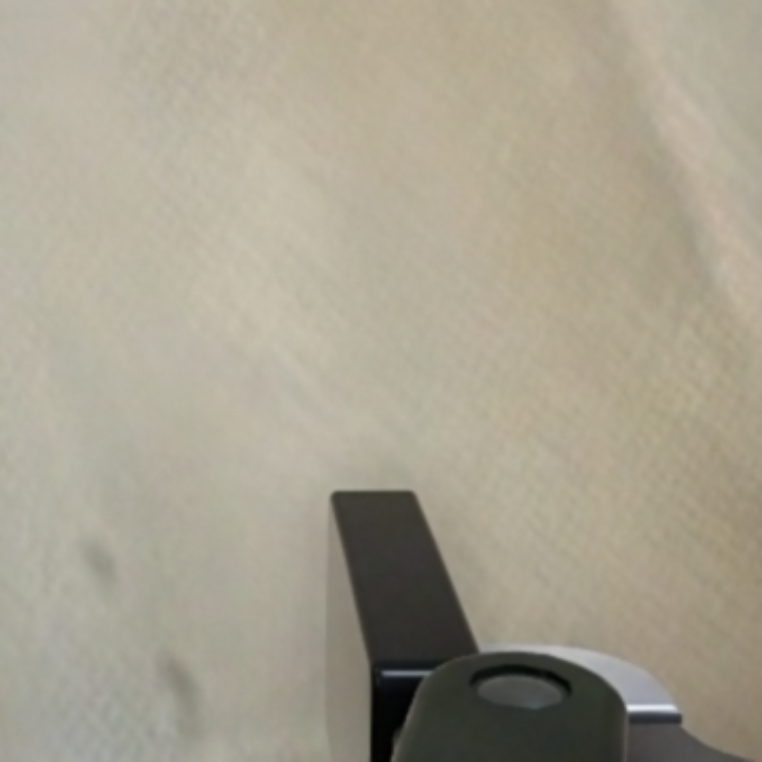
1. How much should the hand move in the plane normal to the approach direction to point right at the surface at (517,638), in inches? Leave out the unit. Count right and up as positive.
1.6, -0.5
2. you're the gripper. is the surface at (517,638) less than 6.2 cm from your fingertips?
yes
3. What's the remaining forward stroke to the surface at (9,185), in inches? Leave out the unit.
1.6
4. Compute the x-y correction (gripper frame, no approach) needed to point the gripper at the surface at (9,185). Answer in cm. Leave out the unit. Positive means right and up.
-1.1, 3.1
